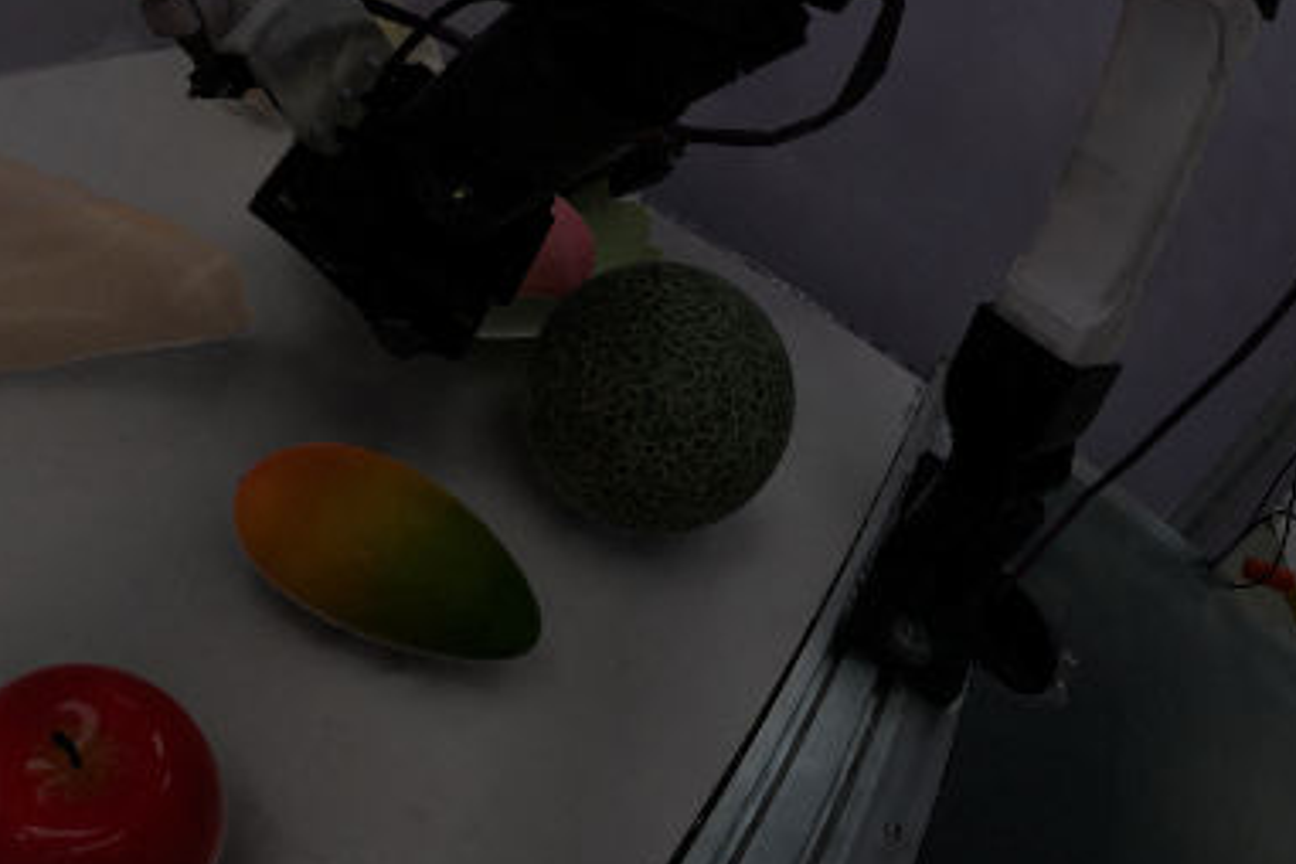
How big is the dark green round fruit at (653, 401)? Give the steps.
Physical size ≈ 11.8 cm
Edges: (561, 494), (755, 301)
Apparent size = √((755 - 561)² + (494 - 301)²) = 274 px
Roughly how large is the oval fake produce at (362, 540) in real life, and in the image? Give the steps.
Physical size ≈ 11.9 cm
Edges: (240, 479), (540, 629)
Apparent size = √((540 - 240)² + (629 - 479)²) = 335 px
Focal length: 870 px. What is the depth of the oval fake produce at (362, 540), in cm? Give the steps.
Depth = focal length · physical size / apparent size = 870 · 11.9 / 335 = 30.9 cm
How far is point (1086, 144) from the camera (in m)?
0.321
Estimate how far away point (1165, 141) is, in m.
0.288
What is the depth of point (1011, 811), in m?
0.341
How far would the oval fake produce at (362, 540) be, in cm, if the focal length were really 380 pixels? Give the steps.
Depth = focal length · physical size / apparent size = 380 · 11.9 / 335 = 13.5 cm
